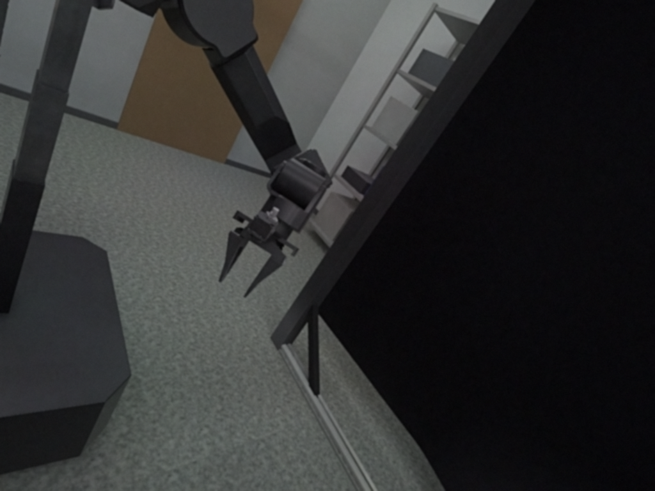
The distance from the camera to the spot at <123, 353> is 0.893 m.
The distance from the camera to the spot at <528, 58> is 1.136 m.
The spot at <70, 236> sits 1.120 m from the camera.
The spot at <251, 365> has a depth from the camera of 1.424 m.
